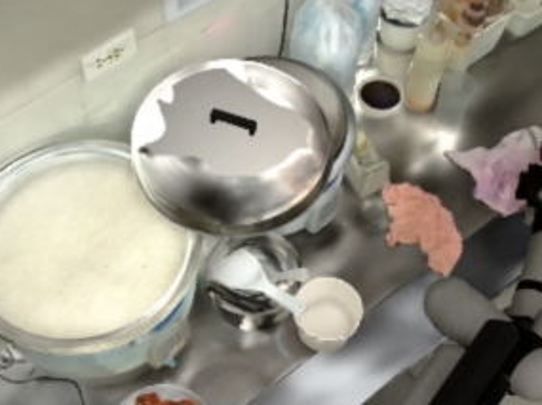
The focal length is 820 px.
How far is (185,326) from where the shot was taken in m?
1.601

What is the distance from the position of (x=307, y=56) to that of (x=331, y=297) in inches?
21.97

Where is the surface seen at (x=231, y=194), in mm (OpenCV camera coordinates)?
(-75, -13, 1532)

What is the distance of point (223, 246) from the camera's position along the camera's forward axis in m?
1.708

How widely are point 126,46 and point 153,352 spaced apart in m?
0.594

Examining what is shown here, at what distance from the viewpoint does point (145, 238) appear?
1572 mm

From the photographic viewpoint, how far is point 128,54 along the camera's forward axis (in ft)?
5.352

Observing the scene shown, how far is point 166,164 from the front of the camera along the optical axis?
5.124 feet

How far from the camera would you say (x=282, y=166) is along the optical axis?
5.142 ft

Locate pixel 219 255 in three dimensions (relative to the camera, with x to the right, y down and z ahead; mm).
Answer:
(-108, 113, 1720)

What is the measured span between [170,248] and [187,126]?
24.0 cm

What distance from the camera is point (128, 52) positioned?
5.337 feet

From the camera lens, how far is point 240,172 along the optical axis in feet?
5.101
